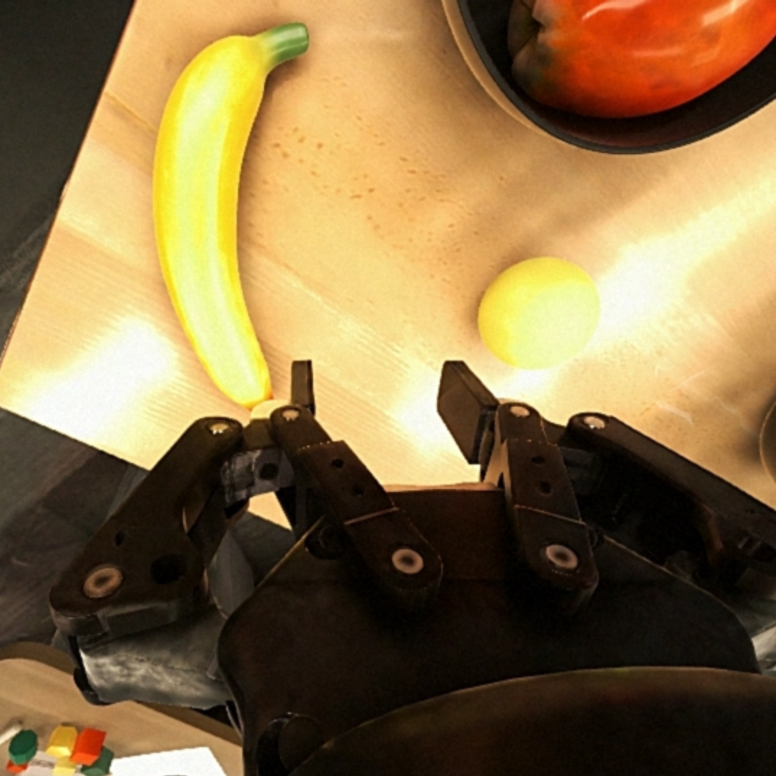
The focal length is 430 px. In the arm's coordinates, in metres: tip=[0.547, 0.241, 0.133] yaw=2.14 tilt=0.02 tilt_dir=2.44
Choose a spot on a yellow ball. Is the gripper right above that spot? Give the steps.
Yellow ball: at (545, 319)
Going straight down, the gripper lands at: (341, 310)
Gap right in the picture ~ 0.091 m
Gap up in the picture ~ 0.012 m, after correcting for the viewing angle (in raw pixels, the point is below the landing spot)
Picture right, in the arm's axes = (cos(yaw), sin(yaw)) = (cos(2.14), sin(2.14)) = (-0.539, 0.842)
Picture up, in the arm's axes = (-sin(yaw), cos(yaw)) = (-0.842, -0.539)
Move = gap right * picture right + gap up * picture up = 0.091 * (-0.539, 0.842) + 0.012 * (-0.842, -0.539) = (-0.059, 0.070) m
New position = tip + move = (0.547, 0.241) + (-0.059, 0.070) = (0.488, 0.311) m
Distance to move = sqrt((-0.059)**2 + 0.070**2) = 0.092 m
Lined up (within 0.02 m)? 0.092 >= 0.02, so no
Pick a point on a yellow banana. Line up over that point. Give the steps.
Yellow banana: at (224, 346)
Going straight down, the gripper lands at: (341, 310)
Gap right in the picture ~ -0.065 m
Gap up in the picture ~ -0.008 m
Picture right, in the arm's axes = (cos(yaw), sin(yaw)) = (cos(2.14), sin(2.14)) = (-0.539, 0.842)
Picture up, in the arm's axes = (-sin(yaw), cos(yaw)) = (-0.842, -0.539)
Move = gap right * picture right + gap up * picture up = -0.065 * (-0.539, 0.842) + (-0.008) * (-0.842, -0.539) = (0.042, -0.050) m
New position = tip + move = (0.547, 0.241) + (0.042, -0.050) = (0.589, 0.191) m
Distance to move = sqrt(0.042**2 + (-0.050)**2) = 0.065 m
Lined up already (within 0.02 m)? 0.065 >= 0.02, so no
